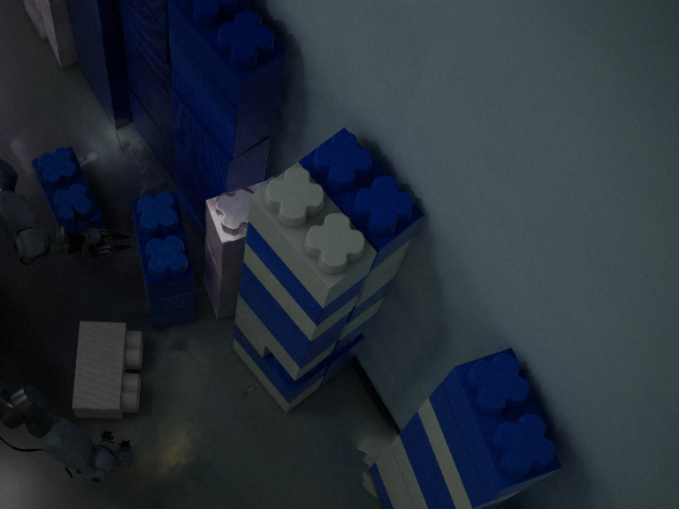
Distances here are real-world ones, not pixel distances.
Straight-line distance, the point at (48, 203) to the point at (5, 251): 22 centimeters.
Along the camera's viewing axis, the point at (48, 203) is 404 centimeters out.
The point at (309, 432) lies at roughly 393 centimeters from the camera.
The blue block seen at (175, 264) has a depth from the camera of 354 centimeters.
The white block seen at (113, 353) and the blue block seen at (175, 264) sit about 46 centimeters from each other.
